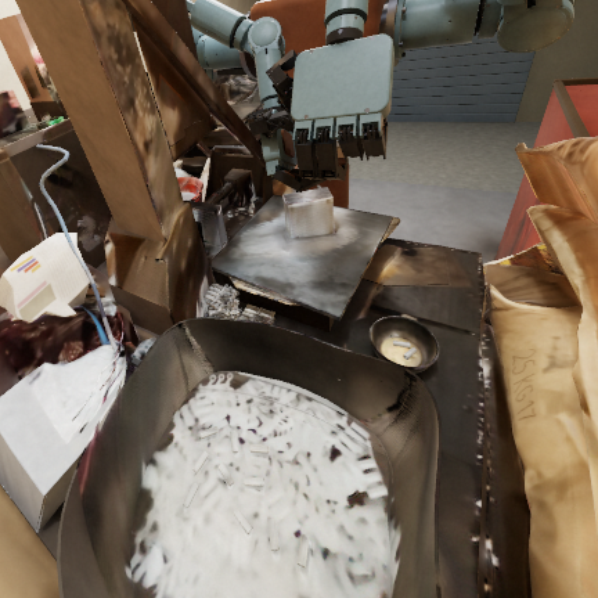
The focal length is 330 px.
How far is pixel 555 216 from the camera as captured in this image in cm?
77.4

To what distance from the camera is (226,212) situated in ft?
2.831

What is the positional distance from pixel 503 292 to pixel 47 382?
1.014 metres

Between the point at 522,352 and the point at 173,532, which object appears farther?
the point at 522,352

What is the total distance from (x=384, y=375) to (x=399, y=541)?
0.526ft

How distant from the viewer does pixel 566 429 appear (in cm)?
58.6

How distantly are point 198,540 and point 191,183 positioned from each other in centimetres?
79.7

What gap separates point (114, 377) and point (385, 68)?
1.960 feet

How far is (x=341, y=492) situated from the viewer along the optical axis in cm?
52.1

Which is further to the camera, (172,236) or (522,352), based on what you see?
(522,352)

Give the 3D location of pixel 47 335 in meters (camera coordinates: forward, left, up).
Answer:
(0.568, 0.495, -0.076)

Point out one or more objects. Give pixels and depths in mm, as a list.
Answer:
- small bowl [425, 352]: 687 mm
- dark basin [367, 392]: 542 mm
- grey steel plate [341, 256]: 715 mm

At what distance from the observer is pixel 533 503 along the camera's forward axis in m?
0.572

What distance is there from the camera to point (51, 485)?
444 millimetres

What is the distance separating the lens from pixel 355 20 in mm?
341

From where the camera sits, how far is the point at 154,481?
19.48 inches

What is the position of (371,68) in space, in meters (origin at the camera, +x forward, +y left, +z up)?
(0.347, -0.075, 0.256)

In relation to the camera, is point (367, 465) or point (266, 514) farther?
point (367, 465)
